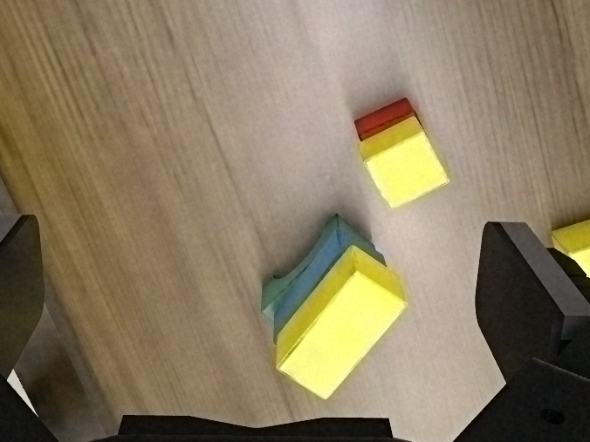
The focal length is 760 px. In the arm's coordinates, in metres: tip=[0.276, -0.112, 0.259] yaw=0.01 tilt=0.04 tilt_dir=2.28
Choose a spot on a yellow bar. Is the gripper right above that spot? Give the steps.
Yellow bar: pixel (341, 305)
Spot straight below the gripper: (279, 51)
Offset right in the image ≈ 0.030 m
Offset up in the image ≈ -0.097 m
Image right, in the arm's axes = (cos(yaw), sin(yaw)) = (cos(0.01), sin(0.01)) = (1.000, 0.010)
Image up, in the arm's axes = (-sin(yaw), cos(yaw)) = (-0.010, 1.000)
Move = offset right × image right + offset up × image up = 0.030 × (1.000, 0.010) + (-0.097) × (-0.010, 1.000) = (0.031, -0.097) m
Target = tip + move = (0.276, -0.112) + (0.031, -0.097) = (0.307, -0.209) m
Length of the move = √(0.031² + (-0.097)²) = 0.102 m
Lined up (within 0.02 m)? 0.102 ≥ 0.02, so no
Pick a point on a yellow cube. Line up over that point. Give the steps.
Yellow cube: pixel (390, 162)
Spot straight below the gripper: (279, 51)
Offset right in the image ≈ 0.052 m
Offset up in the image ≈ -0.041 m
Image right, in the arm's axes = (cos(yaw), sin(yaw)) = (cos(0.01), sin(0.01)) = (1.000, 0.010)
Image up, in the arm's axes = (-sin(yaw), cos(yaw)) = (-0.010, 1.000)
Move = offset right × image right + offset up × image up = 0.052 × (1.000, 0.010) + (-0.041) × (-0.010, 1.000) = (0.052, -0.040) m
Target = tip + move = (0.276, -0.112) + (0.052, -0.040) = (0.328, -0.152) m
Length of the move = √(0.052² + (-0.040)²) = 0.066 m
Already lined up (within 0.02 m)? 0.066 ≥ 0.02, so no
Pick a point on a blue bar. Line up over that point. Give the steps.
Blue bar: pixel (335, 253)
Spot straight below the gripper: (279, 51)
Offset right in the image ≈ 0.029 m
Offset up in the image ≈ -0.088 m
Image right, in the arm's axes = (cos(yaw), sin(yaw)) = (cos(0.01), sin(0.01)) = (1.000, 0.010)
Image up, in the arm's axes = (-sin(yaw), cos(yaw)) = (-0.010, 1.000)
Move = offset right × image right + offset up × image up = 0.029 × (1.000, 0.010) + (-0.088) × (-0.010, 1.000) = (0.030, -0.088) m
Target = tip + move = (0.276, -0.112) + (0.030, -0.088) = (0.306, -0.200) m
Length of the move = √(0.030² + (-0.088)²) = 0.093 m
Already lined up (within 0.02 m)? 0.093 ≥ 0.02, so no
